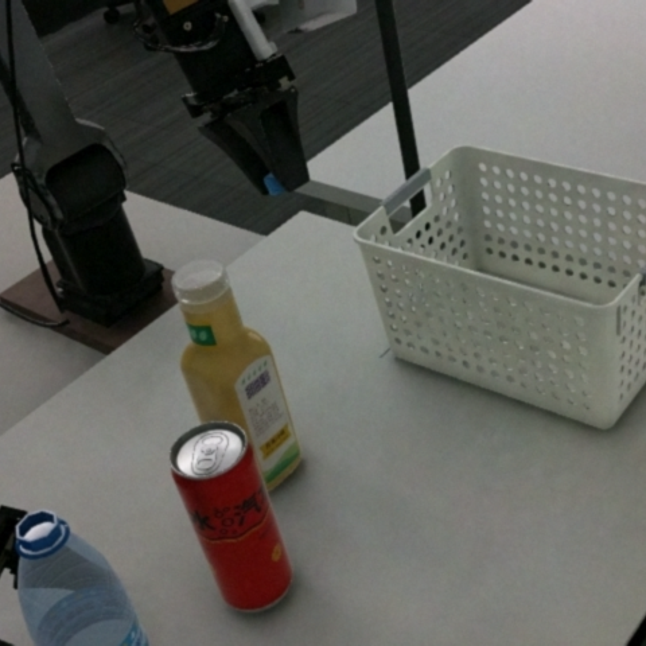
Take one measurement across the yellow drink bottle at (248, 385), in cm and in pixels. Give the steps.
True span ≈ 7.1 cm
Edges: (193, 403), (279, 375)
Apparent span = √((279 − 193)² + (403 − 375)²) = 90 px
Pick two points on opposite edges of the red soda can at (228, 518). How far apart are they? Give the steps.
True span ≈ 5.5 cm
Edges: (195, 532), (270, 502)
Apparent span = √((270 − 195)² + (532 − 502)²) = 81 px
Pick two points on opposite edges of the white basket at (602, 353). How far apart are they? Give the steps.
True span ≈ 21.9 cm
Edges: (495, 391), (544, 160)
Apparent span = √((544 − 495)² + (391 − 160)²) = 236 px
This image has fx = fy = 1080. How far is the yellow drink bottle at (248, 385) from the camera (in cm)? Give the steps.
Depth = focal length × true span ÷ apparent span = 1080 × 7.1 ÷ 90 = 85.2 cm
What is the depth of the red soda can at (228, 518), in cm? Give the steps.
Depth = focal length × true span ÷ apparent span = 1080 × 5.5 ÷ 81 = 73.3 cm
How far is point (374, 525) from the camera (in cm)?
85.8
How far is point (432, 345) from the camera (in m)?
0.969
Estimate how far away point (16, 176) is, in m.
1.069
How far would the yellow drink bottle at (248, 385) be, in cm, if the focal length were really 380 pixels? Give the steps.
Depth = focal length × true span ÷ apparent span = 380 × 7.1 ÷ 90 = 30.0 cm
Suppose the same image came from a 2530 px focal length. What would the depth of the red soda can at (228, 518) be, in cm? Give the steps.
Depth = focal length × true span ÷ apparent span = 2530 × 5.5 ÷ 81 = 171.8 cm
